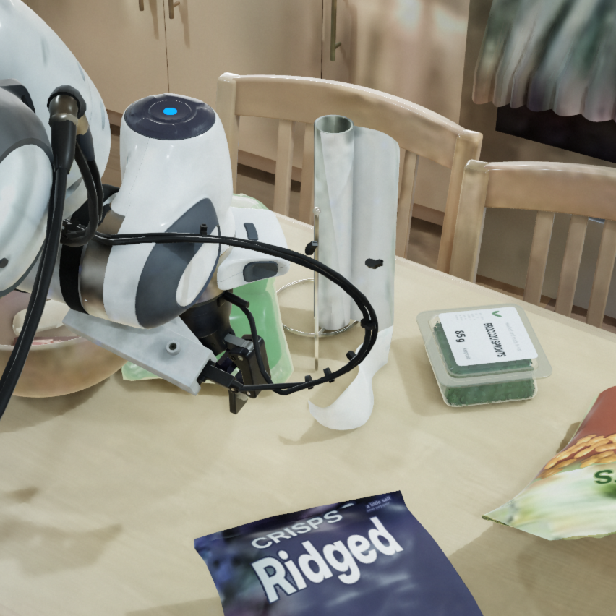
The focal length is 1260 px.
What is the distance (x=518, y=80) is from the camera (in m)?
2.493

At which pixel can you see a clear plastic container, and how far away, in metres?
[507, 362], 1.427 metres

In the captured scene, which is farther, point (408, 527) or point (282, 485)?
point (282, 485)

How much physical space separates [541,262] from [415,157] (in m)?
0.244

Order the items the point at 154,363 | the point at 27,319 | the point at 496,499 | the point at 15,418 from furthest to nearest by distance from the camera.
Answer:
the point at 15,418
the point at 496,499
the point at 154,363
the point at 27,319

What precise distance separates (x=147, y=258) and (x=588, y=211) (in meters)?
0.913

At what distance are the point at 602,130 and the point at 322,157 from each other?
1.303 metres

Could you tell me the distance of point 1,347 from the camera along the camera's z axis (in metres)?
1.317

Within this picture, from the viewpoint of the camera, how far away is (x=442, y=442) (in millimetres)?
1396

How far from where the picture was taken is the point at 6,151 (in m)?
0.531

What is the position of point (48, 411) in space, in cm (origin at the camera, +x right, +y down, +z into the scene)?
(-29.5, 11.7, 143.0)

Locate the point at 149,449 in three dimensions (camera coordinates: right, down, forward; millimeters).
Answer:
(-174, 155, 1382)

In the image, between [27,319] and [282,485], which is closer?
[27,319]

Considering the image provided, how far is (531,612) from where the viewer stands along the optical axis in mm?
1207

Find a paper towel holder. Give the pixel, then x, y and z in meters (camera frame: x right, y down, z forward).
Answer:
(316, 318), at (0.010, 0.012, 1.443)

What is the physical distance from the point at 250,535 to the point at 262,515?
0.485 ft

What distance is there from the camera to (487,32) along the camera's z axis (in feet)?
8.151

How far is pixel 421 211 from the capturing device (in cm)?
313.2

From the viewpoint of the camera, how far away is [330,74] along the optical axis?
2947 mm
